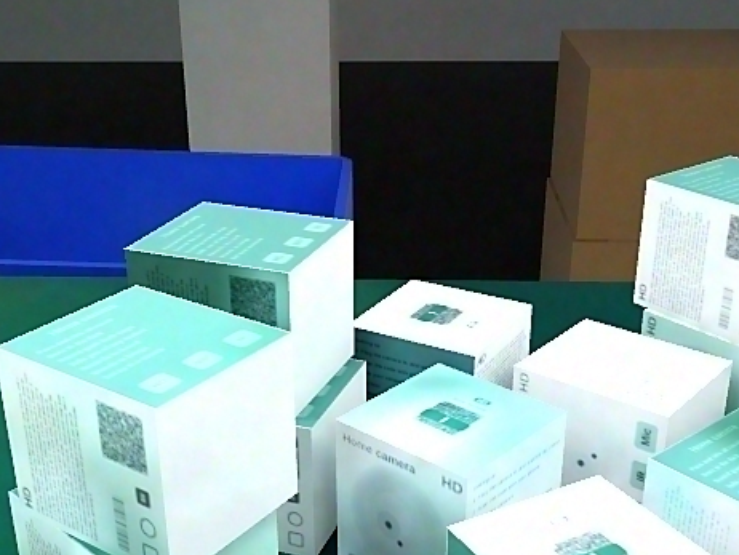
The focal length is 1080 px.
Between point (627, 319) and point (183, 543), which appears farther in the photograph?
point (627, 319)

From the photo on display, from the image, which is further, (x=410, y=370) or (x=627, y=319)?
(x=627, y=319)

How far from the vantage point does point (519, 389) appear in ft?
2.14

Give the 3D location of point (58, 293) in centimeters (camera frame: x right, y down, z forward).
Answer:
(-28.1, 1.5, 97.4)

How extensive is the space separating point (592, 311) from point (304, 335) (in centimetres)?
41.5

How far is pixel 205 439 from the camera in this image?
0.45m

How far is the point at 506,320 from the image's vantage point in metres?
0.68

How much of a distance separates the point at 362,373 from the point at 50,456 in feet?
0.73

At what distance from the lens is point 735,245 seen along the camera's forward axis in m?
0.66

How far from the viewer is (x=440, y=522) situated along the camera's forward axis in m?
0.53

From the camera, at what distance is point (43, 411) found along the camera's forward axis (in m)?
0.47

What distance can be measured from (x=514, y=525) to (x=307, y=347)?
0.17 m

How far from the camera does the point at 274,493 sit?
19.86 inches

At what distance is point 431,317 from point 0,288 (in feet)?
1.58

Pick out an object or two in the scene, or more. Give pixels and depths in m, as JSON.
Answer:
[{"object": "shut box", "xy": [202, 437], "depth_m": 0.451}]

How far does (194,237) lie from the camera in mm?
607

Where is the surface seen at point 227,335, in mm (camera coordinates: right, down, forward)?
(-64, 26, 486)
